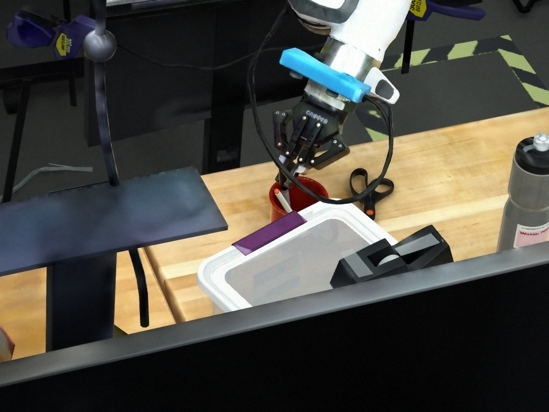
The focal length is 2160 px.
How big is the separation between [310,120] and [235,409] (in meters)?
1.058

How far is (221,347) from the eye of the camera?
211.1cm

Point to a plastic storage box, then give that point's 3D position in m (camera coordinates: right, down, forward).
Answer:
[265,233], at (-0.012, 0.038, 3.030)

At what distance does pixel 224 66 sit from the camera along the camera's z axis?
3.951 meters

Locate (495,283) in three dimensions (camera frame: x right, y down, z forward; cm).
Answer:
(22.5, 7.9, 220.6)

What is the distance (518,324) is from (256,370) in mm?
298

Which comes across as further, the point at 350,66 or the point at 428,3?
the point at 428,3

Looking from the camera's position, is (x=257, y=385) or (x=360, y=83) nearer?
(x=257, y=385)

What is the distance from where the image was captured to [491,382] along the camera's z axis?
231.8 centimetres

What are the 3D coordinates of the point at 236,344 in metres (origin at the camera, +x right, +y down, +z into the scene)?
(-0.038, 0.136, 2.117)

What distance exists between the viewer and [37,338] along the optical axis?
3075mm

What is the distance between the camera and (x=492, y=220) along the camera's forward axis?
332.4 cm

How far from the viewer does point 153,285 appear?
3.170 m

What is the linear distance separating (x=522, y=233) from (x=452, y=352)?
0.907 meters

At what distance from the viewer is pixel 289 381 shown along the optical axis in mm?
2187

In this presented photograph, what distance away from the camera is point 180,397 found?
7.018 feet

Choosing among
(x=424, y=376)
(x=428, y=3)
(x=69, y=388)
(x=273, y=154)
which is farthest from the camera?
(x=428, y=3)

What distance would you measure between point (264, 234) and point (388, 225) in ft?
1.087
